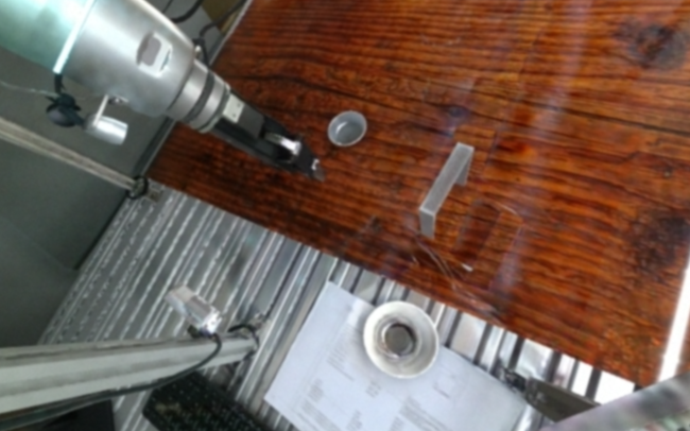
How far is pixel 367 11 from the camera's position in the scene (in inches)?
26.38

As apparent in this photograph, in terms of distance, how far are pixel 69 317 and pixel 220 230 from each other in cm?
41.5

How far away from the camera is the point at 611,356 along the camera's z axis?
14.27 inches

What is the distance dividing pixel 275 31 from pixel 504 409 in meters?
0.89

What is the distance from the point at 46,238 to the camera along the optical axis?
0.59m

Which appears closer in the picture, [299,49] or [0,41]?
[0,41]

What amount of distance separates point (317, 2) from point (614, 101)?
2.149 feet

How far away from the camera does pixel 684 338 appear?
0.35 metres

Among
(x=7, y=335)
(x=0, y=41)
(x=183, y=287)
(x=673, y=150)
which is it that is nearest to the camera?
(x=0, y=41)

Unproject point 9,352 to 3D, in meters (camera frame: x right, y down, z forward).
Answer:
(-0.248, 0.101, 0.200)

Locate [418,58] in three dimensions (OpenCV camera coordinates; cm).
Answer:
(14.4, -31.2, 58.7)

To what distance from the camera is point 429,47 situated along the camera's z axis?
59.0 cm

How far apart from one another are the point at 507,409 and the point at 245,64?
0.86m

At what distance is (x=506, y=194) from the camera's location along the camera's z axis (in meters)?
0.46

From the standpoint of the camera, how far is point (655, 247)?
1.270 ft

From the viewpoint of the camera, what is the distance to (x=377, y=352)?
41.2 centimetres

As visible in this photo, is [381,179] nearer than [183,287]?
No
